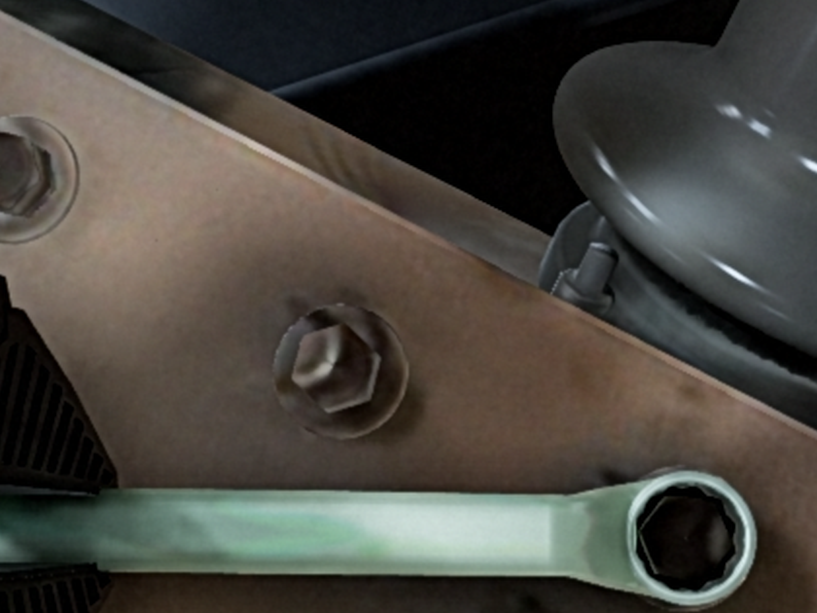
The gripper needs to line up with the flange bolt at (10, 158); what side-to-side move does that take? Answer: Estimate: 1.1 centimeters to the left.
how far in front of the tool tip is the flange bolt at (10, 158), along the approach Answer: 0.8 centimeters from the fingertips.
